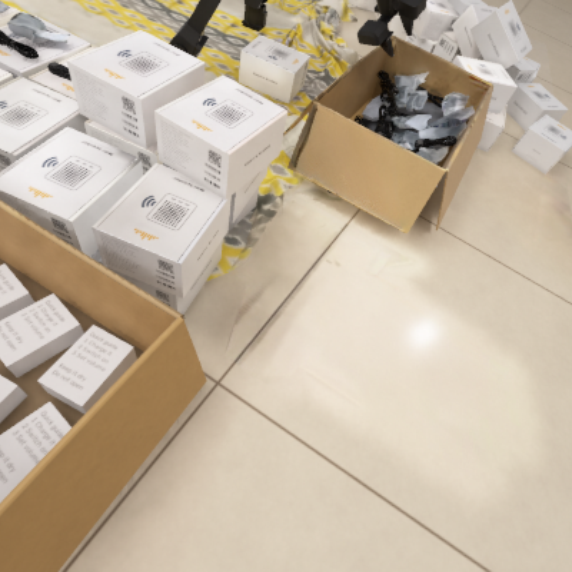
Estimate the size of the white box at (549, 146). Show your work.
Physical size ≈ 13.5 cm
Opposite edges: (527, 130), (563, 156)
Size in pixels = √((563 - 527)² + (156 - 130)²) = 44 px
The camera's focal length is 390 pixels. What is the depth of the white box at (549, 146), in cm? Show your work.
Distance from the camera = focal length × physical size / size in pixels = 390 × 13.5 / 44 = 119.7 cm
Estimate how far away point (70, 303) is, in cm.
63.2
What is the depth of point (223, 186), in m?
0.591
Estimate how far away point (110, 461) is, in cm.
43.9
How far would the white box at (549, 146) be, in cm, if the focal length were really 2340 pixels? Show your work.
Distance from the camera = focal length × physical size / size in pixels = 2340 × 13.5 / 44 = 718.0 cm
